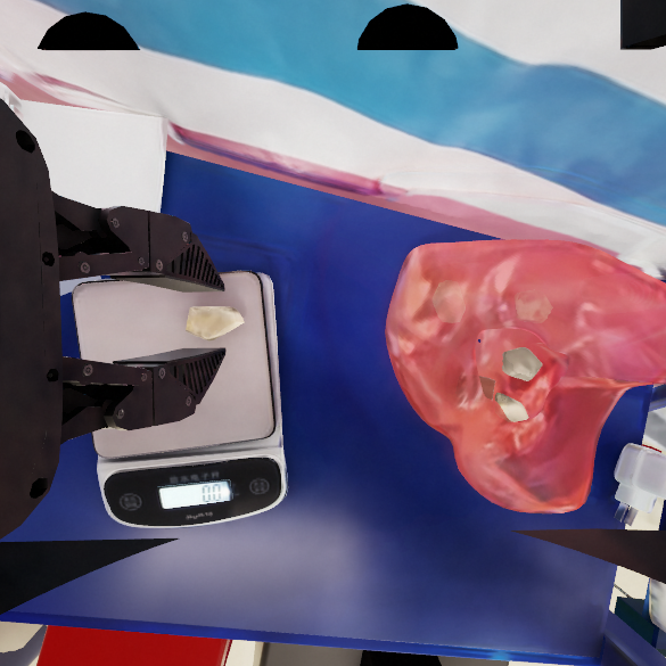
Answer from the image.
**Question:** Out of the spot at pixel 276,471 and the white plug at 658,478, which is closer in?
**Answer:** spot at pixel 276,471

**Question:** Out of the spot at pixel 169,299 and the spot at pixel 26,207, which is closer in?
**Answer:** spot at pixel 26,207

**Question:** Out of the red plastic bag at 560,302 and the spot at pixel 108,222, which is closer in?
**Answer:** spot at pixel 108,222

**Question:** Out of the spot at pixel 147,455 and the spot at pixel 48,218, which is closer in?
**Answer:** spot at pixel 48,218

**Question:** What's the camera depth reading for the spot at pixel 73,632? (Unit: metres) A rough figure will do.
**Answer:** 0.49

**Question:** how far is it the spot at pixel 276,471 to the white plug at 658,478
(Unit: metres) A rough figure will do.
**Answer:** 0.34

